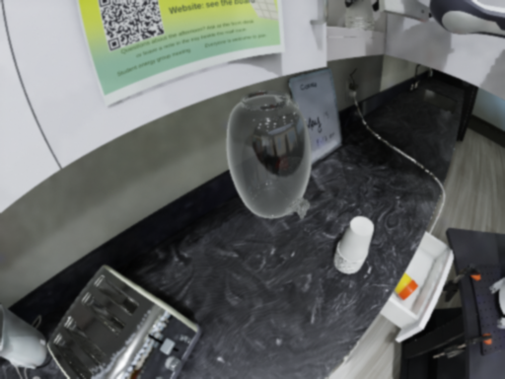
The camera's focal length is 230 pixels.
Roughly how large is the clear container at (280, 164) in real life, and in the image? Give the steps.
Actual size ≈ 36.2 cm
Opposite edges: (269, 90), (269, 218)
Size in pixels = 218 - 90 = 128 px
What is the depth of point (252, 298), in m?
0.508
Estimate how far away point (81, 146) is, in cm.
16.6
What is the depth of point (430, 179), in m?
0.747
